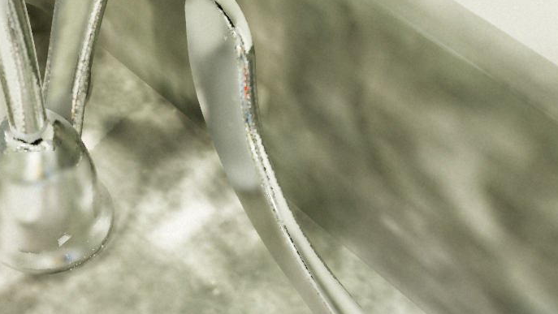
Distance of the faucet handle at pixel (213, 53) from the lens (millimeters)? 191 millimetres
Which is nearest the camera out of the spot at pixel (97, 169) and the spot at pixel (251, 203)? The spot at pixel (251, 203)
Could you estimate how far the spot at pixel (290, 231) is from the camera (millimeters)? 196 millimetres
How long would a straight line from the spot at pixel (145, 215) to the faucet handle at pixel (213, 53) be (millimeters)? 100 millimetres
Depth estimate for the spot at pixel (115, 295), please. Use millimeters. 256 millimetres
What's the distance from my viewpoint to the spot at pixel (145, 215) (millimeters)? 276 millimetres
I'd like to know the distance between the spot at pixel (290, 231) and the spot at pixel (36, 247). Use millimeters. 96 millimetres
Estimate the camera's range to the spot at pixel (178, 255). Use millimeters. 268 millimetres
